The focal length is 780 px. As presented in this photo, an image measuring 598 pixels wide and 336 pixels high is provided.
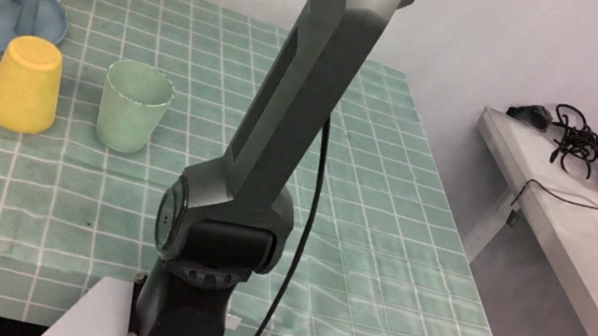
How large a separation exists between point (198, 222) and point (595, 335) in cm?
68.3

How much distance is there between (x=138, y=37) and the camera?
1.05m

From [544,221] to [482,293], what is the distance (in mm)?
549

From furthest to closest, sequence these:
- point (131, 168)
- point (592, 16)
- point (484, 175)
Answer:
point (484, 175)
point (592, 16)
point (131, 168)

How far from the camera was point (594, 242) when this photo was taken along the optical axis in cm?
118.7

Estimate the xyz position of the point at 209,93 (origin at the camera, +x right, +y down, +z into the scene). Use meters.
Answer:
(-0.118, -0.099, 1.022)

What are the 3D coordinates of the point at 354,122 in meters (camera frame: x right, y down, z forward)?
(0.079, -0.065, 1.131)

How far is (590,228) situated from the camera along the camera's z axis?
47.78 inches

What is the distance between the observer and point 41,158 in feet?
2.62

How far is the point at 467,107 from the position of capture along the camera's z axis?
4.503 ft

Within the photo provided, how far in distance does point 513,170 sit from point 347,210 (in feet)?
1.36

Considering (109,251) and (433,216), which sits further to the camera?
(433,216)

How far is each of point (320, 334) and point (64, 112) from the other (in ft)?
1.24

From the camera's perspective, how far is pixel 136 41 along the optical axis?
3.404 ft

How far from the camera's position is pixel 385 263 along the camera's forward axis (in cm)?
92.5

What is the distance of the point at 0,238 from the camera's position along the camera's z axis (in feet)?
2.30

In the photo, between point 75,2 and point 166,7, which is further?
point 166,7
